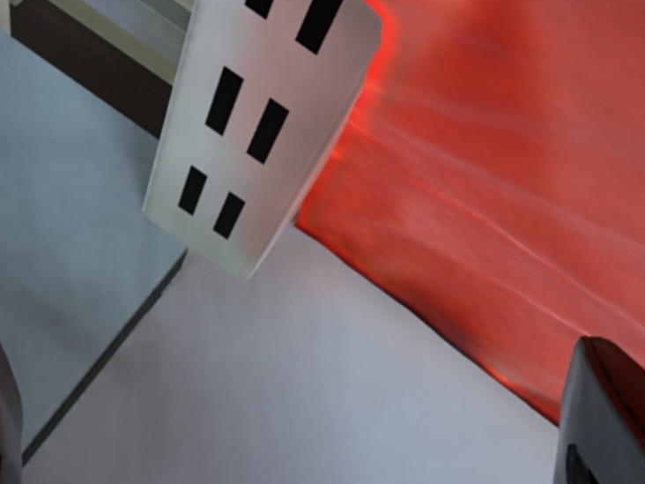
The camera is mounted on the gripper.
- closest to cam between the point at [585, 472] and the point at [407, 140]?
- Should be the point at [585, 472].
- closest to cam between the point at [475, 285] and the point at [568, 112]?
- Should be the point at [568, 112].
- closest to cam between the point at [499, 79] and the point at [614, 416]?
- Should be the point at [614, 416].
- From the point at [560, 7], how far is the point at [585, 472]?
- Around 5.2 cm, point to point.
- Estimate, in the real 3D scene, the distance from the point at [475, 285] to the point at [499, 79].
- Best guess: 8.1 cm.
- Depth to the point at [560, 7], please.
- Approximately 9.2 cm.
